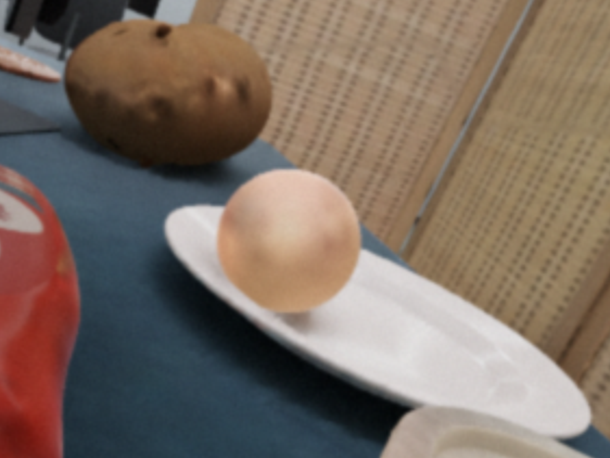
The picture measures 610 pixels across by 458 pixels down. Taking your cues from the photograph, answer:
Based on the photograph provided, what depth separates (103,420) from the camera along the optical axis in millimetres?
174

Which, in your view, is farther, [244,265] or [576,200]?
[576,200]

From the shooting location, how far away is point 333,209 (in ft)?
0.90

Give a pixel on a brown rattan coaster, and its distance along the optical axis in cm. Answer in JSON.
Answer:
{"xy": [7, 66], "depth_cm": 64.3}

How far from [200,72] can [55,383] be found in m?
0.38

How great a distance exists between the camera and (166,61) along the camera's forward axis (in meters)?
0.46

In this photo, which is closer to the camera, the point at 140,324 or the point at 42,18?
the point at 42,18

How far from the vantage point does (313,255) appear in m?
0.27

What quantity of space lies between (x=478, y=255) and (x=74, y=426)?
86.4 cm

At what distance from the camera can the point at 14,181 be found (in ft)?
0.58

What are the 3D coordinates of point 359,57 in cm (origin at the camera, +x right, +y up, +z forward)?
(8.2, 27.4, 109.5)

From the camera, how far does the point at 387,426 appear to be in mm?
249

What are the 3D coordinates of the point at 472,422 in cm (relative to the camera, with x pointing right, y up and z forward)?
(3.0, -3.6, 13.1)

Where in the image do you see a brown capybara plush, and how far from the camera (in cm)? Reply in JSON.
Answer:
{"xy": [157, 109], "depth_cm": 45.8}

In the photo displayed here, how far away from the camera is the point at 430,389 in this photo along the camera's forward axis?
0.938ft

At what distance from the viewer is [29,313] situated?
0.400 ft

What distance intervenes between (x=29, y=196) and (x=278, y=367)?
4.73 inches

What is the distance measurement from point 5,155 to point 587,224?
637 mm
